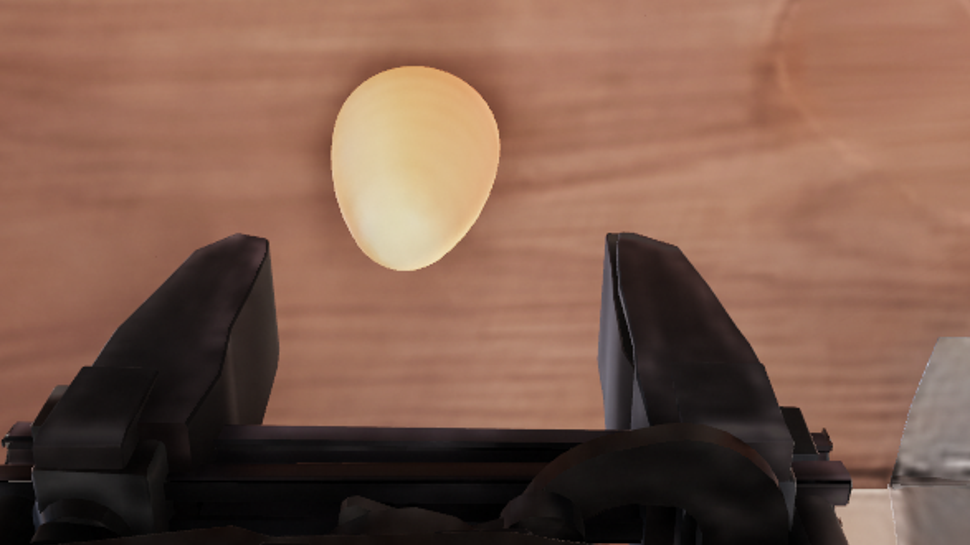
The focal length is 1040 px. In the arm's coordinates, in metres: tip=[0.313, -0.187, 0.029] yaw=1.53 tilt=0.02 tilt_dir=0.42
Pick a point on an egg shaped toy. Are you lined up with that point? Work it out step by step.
Egg shaped toy: at (418, 124)
Spot straight below the gripper: (443, 243)
Offset right in the image ≈ -0.005 m
Offset up in the image ≈ 0.015 m
Image right, in the arm's axes = (cos(yaw), sin(yaw)) = (cos(1.53), sin(1.53)) = (0.041, 0.999)
Image up, in the arm's axes = (-sin(yaw), cos(yaw)) = (-0.999, 0.041)
Move = offset right × image right + offset up × image up = -0.005 × (0.041, 0.999) + 0.015 × (-0.999, 0.041) = (-0.015, -0.004) m
Target = tip + move = (0.313, -0.187) + (-0.015, -0.004) = (0.298, -0.191) m
Length of the move = √((-0.015)² + (-0.004)²) = 0.016 m
Lined up (within 0.02 m)? 0.016 < 0.02, so yes
